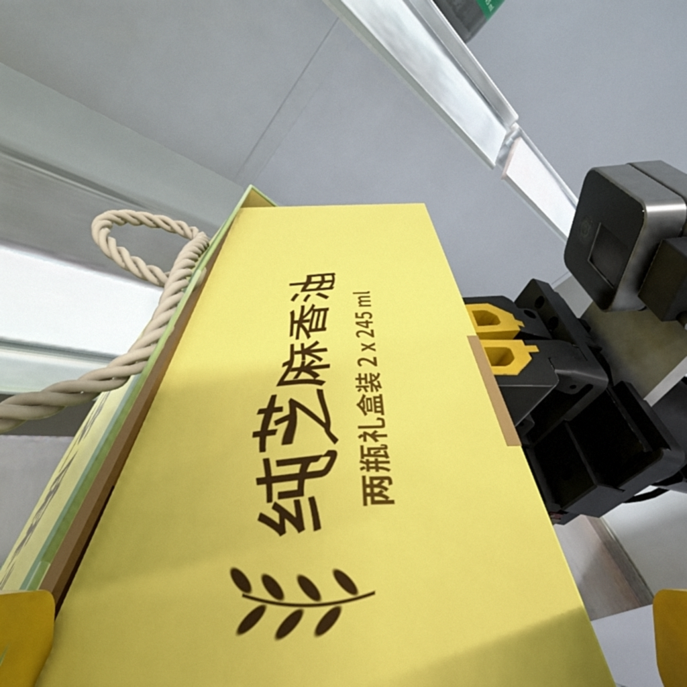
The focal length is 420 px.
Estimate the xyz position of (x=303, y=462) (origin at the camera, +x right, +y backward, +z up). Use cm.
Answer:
(-0.9, -8.9, -2.6)

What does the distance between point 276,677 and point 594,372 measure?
144 mm

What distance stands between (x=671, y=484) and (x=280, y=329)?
0.194m

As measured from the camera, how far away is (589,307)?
0.190m

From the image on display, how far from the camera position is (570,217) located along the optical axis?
0.394m

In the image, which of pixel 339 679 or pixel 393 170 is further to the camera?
pixel 393 170

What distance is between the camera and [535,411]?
0.174 m

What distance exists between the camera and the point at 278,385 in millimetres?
106

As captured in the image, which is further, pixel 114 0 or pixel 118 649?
pixel 114 0

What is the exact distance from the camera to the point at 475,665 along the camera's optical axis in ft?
0.203

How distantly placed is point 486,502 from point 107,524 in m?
0.073

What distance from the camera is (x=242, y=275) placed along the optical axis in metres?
0.148

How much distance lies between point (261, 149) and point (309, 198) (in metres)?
0.114

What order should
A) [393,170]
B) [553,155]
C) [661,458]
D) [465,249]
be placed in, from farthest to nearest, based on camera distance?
[465,249] → [553,155] → [393,170] → [661,458]

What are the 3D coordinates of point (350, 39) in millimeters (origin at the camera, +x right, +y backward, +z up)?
(8, -496, 362)

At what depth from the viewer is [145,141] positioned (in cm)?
50.3

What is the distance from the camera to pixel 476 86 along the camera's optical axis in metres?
0.268
